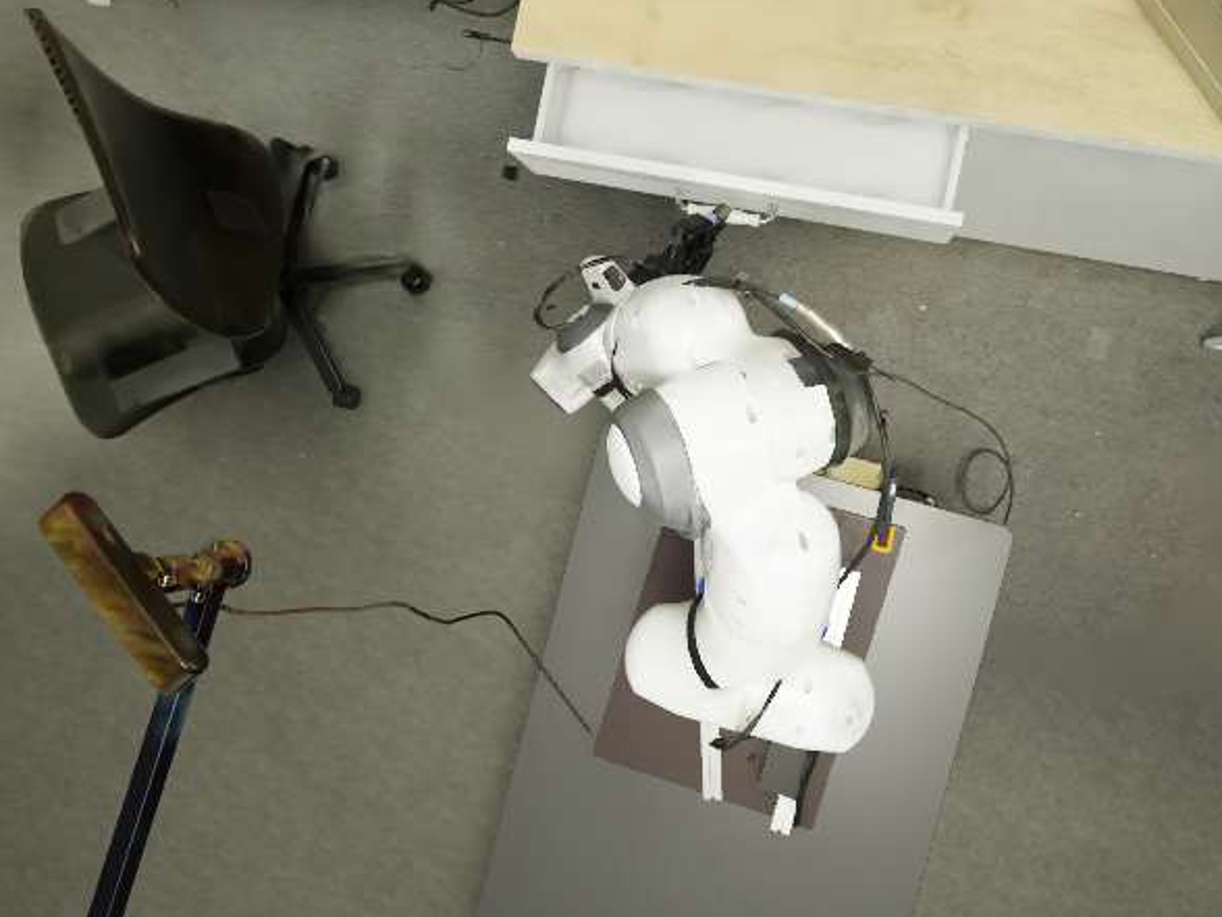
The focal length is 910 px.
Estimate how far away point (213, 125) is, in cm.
177.3
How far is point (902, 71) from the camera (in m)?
1.129
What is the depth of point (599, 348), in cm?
105.2
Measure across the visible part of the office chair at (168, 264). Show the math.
True span ≈ 67.5 cm
Endpoints: (86, 430), (237, 127)
Span in pixels = √((237 − 86)² + (430 − 127)²) = 339 px
